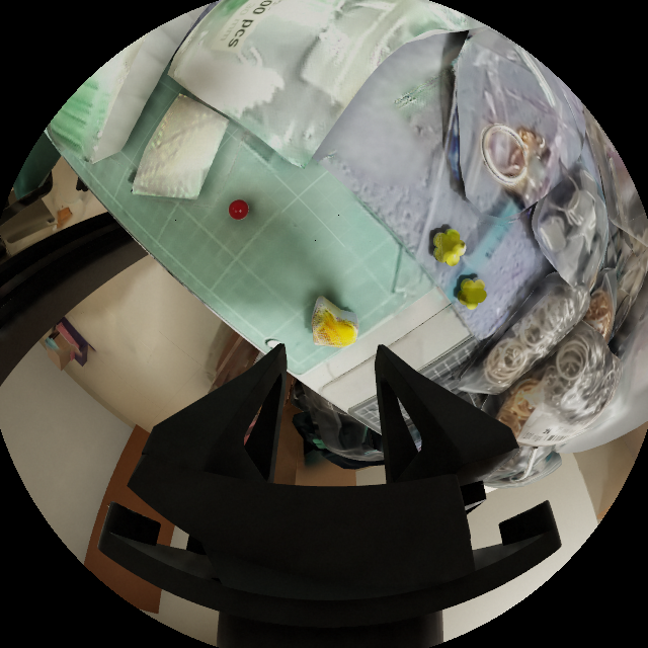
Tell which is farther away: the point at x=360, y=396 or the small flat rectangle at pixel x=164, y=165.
The point at x=360, y=396.
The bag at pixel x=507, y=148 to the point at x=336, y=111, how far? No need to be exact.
About 0.09 meters.
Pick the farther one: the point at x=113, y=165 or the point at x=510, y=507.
The point at x=510, y=507.
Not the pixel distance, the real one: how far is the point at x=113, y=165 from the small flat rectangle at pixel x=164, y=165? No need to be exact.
About 0.05 meters.
